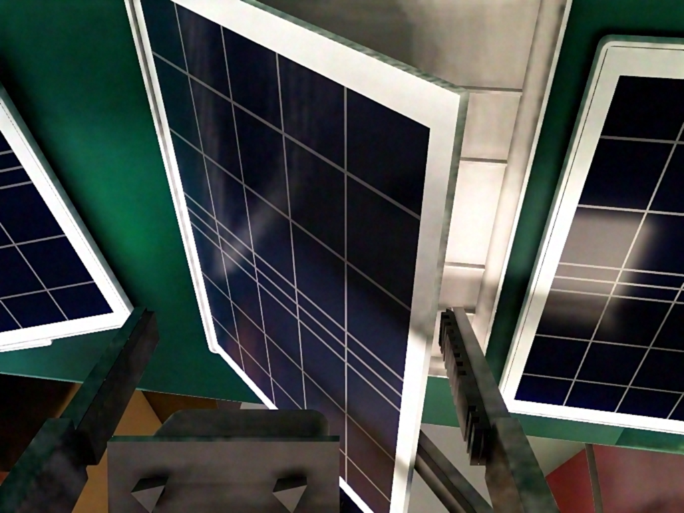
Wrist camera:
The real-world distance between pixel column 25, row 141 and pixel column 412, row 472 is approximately 22.3 cm.
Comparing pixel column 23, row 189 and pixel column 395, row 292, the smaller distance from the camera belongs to pixel column 395, row 292.
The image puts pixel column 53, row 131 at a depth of 27.1 cm.
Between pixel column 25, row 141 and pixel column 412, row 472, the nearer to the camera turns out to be pixel column 412, row 472.
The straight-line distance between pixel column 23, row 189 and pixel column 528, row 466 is 26.3 cm.
